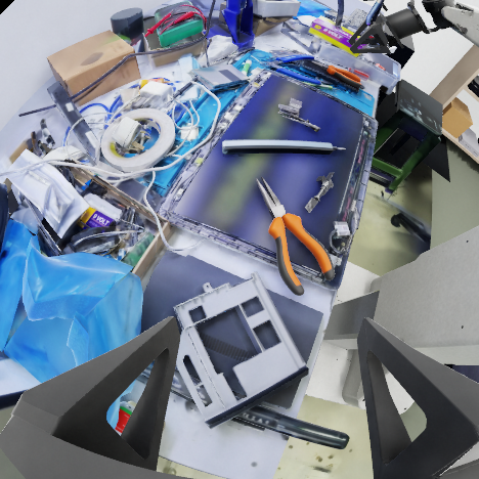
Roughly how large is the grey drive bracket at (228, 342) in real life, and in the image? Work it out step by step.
Actual span: about 14.3 cm
Edges: (202, 292), (260, 403)
Apparent span = sqrt((260 - 202)^2 + (403 - 292)^2) = 125 px
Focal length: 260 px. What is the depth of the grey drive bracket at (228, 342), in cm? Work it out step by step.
Distance from the camera = focal length * actual span / apparent span = 260 * 14.3 / 125 = 29.7 cm
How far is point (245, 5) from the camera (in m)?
0.347
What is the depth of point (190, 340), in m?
0.278
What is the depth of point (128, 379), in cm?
7.0
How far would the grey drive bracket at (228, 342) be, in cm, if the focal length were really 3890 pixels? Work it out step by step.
Distance from the camera = focal length * actual span / apparent span = 3890 * 14.3 / 125 = 445.0 cm
